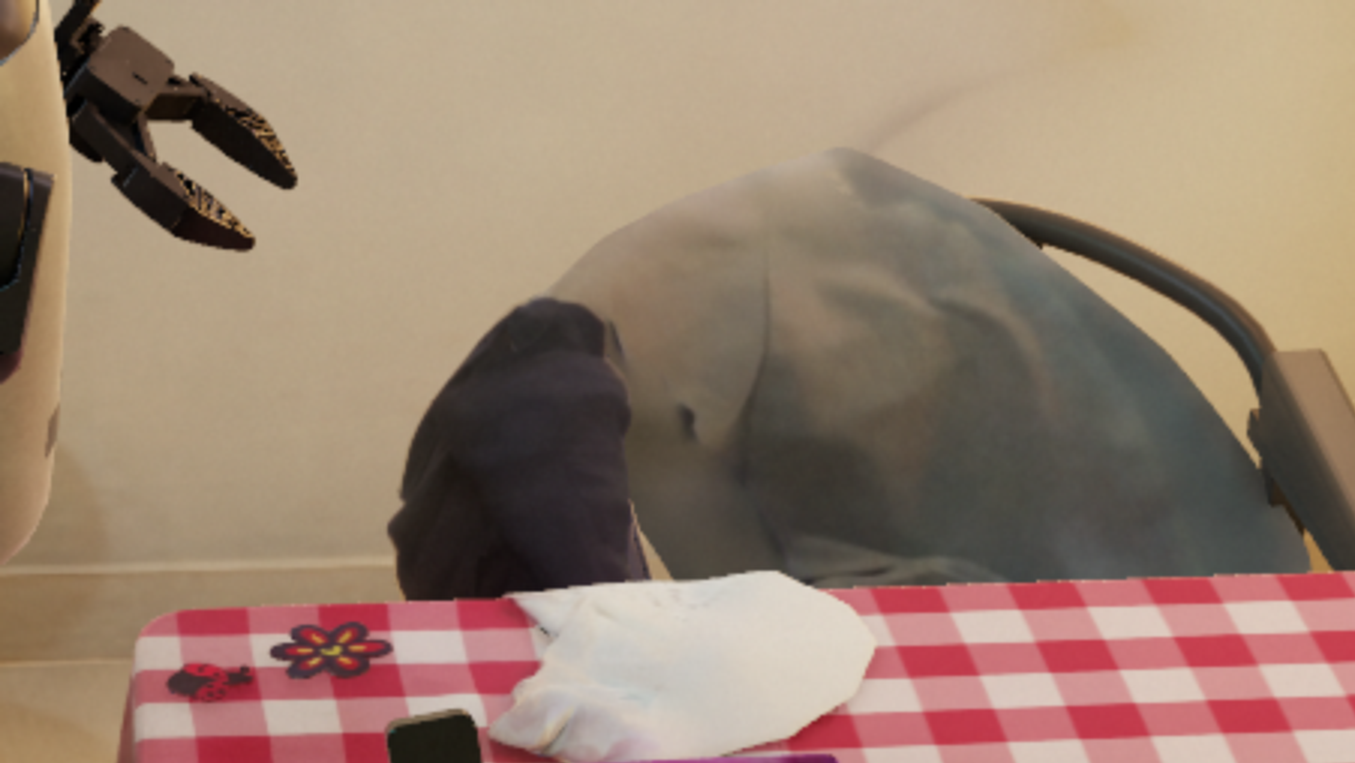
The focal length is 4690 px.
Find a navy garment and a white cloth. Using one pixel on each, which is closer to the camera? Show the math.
Navy garment: at (482, 446), depth ≈ 346.5 cm
White cloth: at (713, 680), depth ≈ 296.5 cm
Depths: 296.5 < 346.5
Answer: white cloth
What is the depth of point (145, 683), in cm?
298.2
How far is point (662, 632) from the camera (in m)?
3.03
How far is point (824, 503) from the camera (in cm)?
369.2
